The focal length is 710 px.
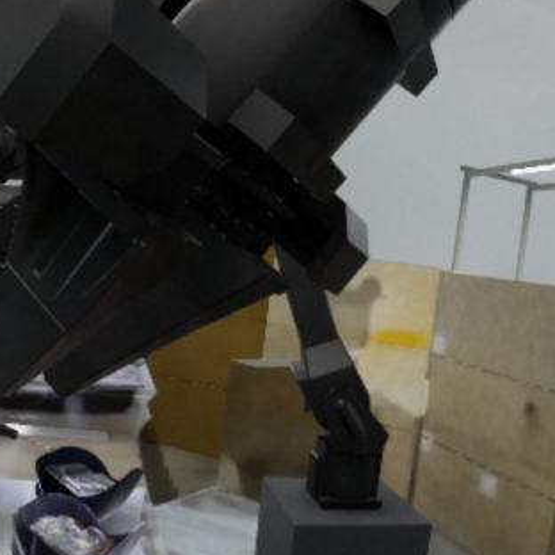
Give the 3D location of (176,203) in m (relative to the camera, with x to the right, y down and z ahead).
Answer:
(-0.023, -0.017, 0.157)

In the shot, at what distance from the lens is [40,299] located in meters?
0.17

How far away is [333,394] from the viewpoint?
0.65 meters

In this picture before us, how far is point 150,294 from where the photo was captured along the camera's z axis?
8.10 inches

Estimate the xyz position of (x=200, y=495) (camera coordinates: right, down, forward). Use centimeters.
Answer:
(-16.7, 44.7, 141.2)

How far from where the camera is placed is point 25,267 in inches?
6.72

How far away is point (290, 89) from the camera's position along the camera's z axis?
0.16 metres

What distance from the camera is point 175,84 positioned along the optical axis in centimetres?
11.5

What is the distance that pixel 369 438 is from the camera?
65.4 centimetres

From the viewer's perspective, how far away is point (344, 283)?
257mm

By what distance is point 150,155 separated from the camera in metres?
0.12

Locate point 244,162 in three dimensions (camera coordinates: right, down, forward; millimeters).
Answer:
(-10, -34, 208)
